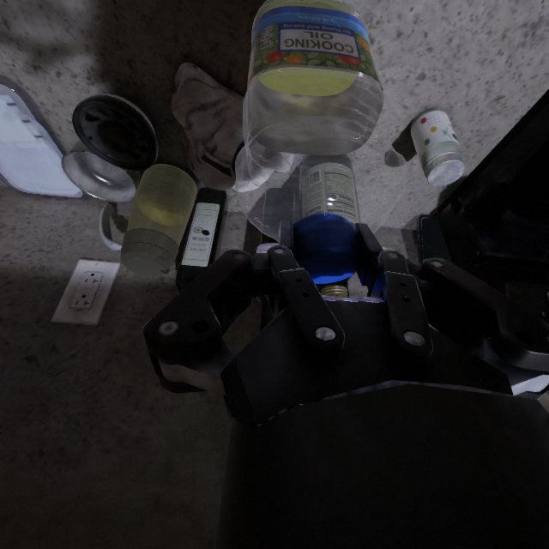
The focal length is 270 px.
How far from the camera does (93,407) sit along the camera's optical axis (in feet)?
1.218

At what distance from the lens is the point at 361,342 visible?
0.084m

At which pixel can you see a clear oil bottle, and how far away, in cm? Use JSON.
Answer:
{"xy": [301, 129], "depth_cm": 16.2}

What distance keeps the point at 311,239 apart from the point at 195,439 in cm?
36.1

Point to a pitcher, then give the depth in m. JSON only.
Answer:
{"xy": [150, 239], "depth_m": 0.396}

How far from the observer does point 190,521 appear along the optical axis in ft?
1.094

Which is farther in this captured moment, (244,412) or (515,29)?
(515,29)

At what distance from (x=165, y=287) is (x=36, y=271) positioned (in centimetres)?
21.8

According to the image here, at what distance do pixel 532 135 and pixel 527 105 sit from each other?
0.128 feet

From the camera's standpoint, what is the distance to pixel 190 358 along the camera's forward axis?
3.32 inches

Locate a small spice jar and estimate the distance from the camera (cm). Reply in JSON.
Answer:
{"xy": [428, 124], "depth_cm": 34.8}

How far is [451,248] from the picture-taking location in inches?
18.69

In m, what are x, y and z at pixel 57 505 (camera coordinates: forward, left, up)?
(0.321, 0.261, -0.277)

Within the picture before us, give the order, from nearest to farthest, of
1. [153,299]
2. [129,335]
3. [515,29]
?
1. [515,29]
2. [129,335]
3. [153,299]

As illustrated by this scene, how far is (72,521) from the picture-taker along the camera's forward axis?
12.48 inches

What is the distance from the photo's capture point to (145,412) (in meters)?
0.378

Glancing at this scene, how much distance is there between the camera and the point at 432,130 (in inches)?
13.41

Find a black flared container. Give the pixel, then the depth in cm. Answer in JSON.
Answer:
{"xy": [110, 115], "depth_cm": 33.7}

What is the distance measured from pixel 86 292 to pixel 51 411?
0.574ft

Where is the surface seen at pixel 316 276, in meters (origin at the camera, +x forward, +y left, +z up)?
(0.169, -0.026, -0.001)

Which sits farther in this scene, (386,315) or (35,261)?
(35,261)
